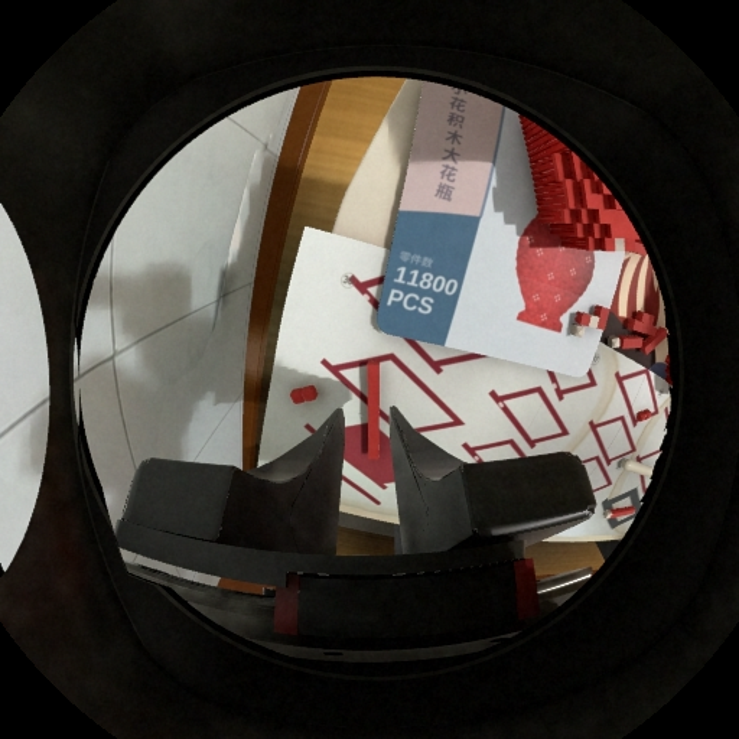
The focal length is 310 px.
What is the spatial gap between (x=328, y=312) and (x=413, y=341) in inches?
2.00

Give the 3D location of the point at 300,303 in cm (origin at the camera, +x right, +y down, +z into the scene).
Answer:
(-3.9, -3.7, 16.8)

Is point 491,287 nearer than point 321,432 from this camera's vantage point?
No

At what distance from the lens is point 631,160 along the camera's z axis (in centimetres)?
1.0

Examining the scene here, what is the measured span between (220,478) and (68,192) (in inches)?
1.50

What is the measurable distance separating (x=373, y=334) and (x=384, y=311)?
0.055 ft

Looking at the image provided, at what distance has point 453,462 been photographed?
78 millimetres

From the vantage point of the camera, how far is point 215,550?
0.099 feet

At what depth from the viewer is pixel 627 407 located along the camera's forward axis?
0.18 meters

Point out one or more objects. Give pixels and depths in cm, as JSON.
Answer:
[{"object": "red brick bar", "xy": [373, 394], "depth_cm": 18.1}, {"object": "instruction booklet", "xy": [482, 207], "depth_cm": 13.8}]

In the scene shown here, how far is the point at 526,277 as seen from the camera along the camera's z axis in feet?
0.50

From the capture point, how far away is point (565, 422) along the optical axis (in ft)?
0.63

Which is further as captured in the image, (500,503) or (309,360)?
(309,360)

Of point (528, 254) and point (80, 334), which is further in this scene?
point (528, 254)

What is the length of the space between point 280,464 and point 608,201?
0.560ft

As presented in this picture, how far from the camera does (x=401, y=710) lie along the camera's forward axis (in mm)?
9

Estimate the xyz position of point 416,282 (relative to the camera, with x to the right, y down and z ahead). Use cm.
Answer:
(2.5, -4.6, 15.6)

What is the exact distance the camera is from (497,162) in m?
0.13
